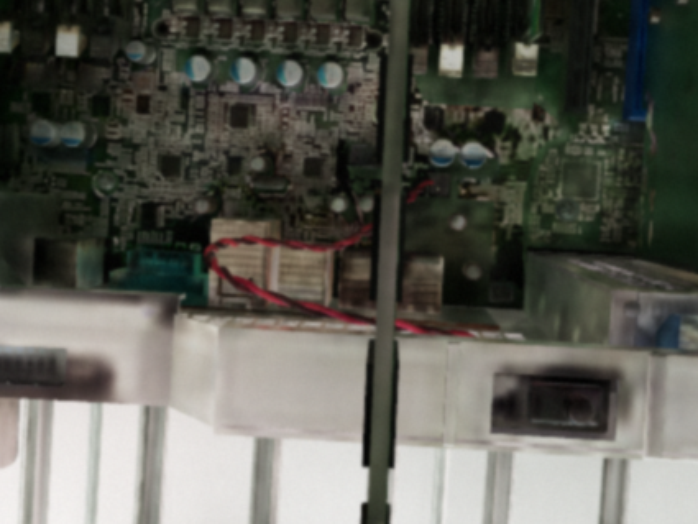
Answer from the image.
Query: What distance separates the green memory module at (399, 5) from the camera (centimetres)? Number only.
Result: 7.1
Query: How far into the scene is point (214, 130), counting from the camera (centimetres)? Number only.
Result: 28.3
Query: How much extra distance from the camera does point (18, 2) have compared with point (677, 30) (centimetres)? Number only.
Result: 4.8
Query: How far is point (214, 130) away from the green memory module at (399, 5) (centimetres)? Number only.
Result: 21.8
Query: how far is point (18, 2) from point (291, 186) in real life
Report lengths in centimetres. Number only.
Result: 10.2
